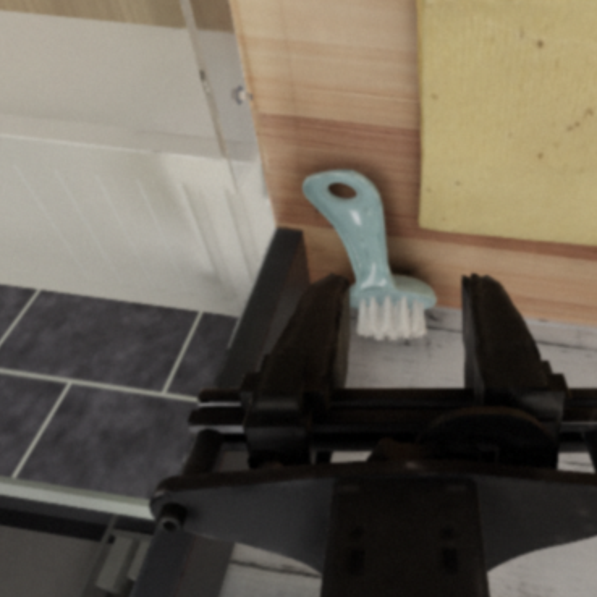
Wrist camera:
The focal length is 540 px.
Query: How far is the surface at (277, 26) from where the picture was taken?
(A) 16 cm
(B) 27 cm
(C) 46 cm
(D) 10 cm
Result: A
Query: Need depth of the light blue brush at (368, 249) from the camera.
(A) 79 cm
(B) 43 cm
(C) 23 cm
Result: C
Query: How far back from the lens is the surface at (418, 131)?
(A) 18 cm
(B) 96 cm
(C) 55 cm
(D) 32 cm
Result: A
Query: how far away is the surface at (525, 136) from the camera in this shot
(A) 10 cm
(B) 6 cm
(C) 27 cm
(D) 16 cm
Result: D
Query: In this image, is the surface at (434, 392) over 6 cm away from the camera?
(A) No
(B) Yes
Result: B
Query: Give me the direct distance from the surface at (465, 549) to the light blue brush at (368, 249).
(A) 15 cm
(B) 26 cm
Result: A
Query: What's the distance to the surface at (465, 549) from the camera position?
(A) 10 cm
(B) 7 cm
(C) 15 cm
Result: A
